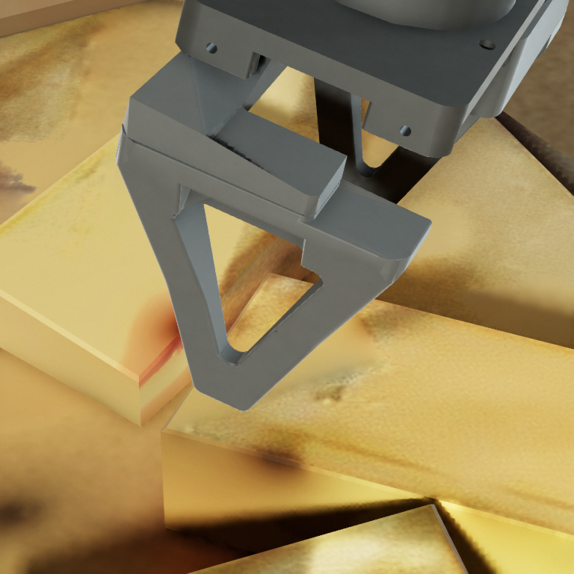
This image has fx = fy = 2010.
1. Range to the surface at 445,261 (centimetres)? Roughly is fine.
72
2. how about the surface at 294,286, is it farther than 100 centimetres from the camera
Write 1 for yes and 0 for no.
0
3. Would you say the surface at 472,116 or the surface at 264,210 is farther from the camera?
surface at 472,116
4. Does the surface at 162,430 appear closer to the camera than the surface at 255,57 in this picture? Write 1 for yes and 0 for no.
0
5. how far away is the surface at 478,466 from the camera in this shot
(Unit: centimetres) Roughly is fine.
58
